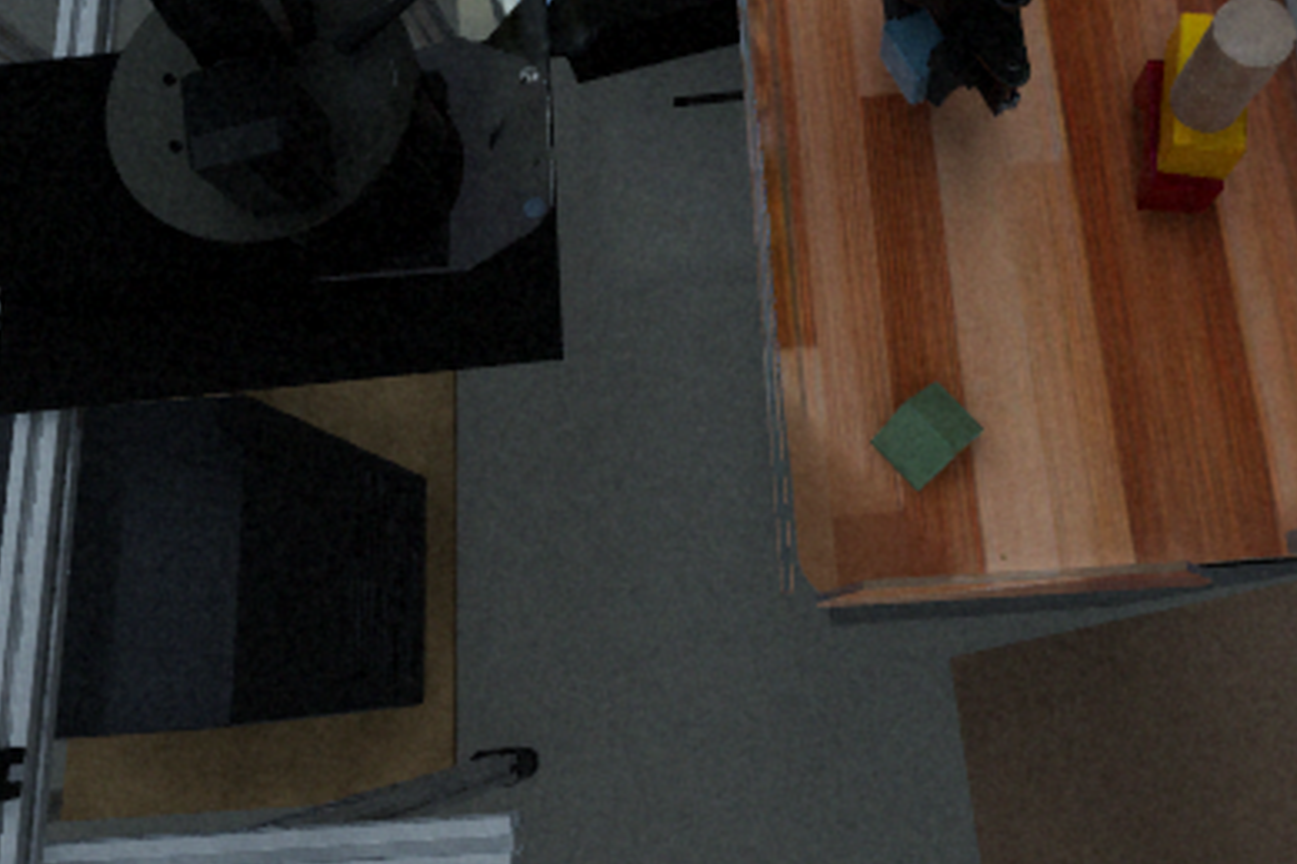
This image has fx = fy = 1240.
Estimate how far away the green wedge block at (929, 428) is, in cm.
52.1
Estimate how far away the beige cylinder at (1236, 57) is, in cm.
43.1
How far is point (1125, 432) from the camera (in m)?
0.525
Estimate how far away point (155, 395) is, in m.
0.536
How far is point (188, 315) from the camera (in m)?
0.546
